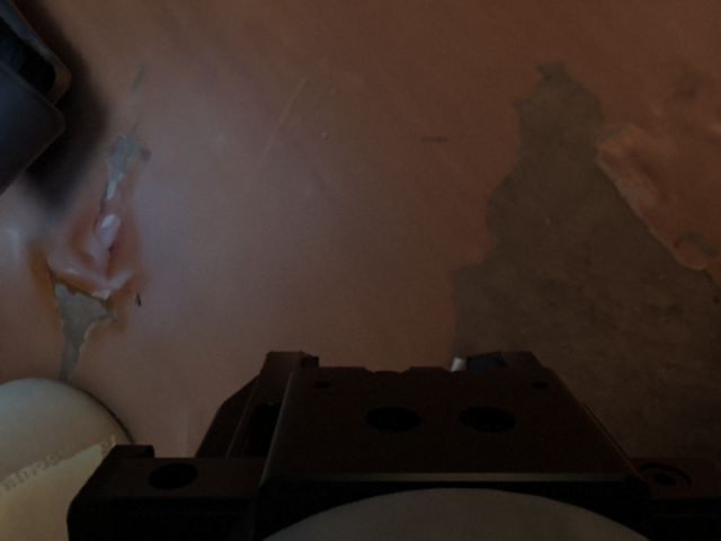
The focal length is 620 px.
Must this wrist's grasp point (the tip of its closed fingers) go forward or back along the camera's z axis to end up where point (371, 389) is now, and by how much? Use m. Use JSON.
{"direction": "back", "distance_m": 0.089}

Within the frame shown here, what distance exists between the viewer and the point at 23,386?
25.0 cm

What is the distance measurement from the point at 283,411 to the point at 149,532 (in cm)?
2.2

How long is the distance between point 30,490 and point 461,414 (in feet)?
0.639

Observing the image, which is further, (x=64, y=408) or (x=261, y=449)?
(x=64, y=408)

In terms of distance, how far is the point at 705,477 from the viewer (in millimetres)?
75

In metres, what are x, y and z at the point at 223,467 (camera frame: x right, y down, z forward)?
(-0.017, 0.025, 0.077)

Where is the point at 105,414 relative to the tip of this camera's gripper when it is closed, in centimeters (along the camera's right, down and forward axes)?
(-11.2, 3.3, 8.9)

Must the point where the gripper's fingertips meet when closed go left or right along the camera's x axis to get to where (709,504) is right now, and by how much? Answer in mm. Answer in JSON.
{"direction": "right", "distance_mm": 32}

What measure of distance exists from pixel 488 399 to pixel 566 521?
0.068 feet

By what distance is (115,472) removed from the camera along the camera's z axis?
0.250 ft

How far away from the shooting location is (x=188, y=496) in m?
0.071

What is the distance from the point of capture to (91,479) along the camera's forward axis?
7.5cm

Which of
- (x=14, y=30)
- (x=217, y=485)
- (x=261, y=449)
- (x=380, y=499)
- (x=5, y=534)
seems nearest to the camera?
(x=380, y=499)

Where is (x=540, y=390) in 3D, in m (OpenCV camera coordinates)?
(0.021, 0.014, 0.072)

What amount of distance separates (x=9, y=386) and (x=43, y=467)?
0.171 feet

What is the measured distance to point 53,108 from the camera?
224 mm

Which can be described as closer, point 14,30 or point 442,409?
point 442,409

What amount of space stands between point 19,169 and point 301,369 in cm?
19.3

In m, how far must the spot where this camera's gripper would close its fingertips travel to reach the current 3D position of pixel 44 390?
0.162

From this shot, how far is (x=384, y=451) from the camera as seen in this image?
0.059 metres

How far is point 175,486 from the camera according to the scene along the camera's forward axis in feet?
0.259

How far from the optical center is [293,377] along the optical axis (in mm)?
78

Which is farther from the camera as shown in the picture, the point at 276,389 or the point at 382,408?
the point at 276,389

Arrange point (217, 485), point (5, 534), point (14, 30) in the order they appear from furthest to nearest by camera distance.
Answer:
point (14, 30), point (5, 534), point (217, 485)

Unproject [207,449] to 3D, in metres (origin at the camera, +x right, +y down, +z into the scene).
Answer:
(-0.026, 0.030, 0.105)
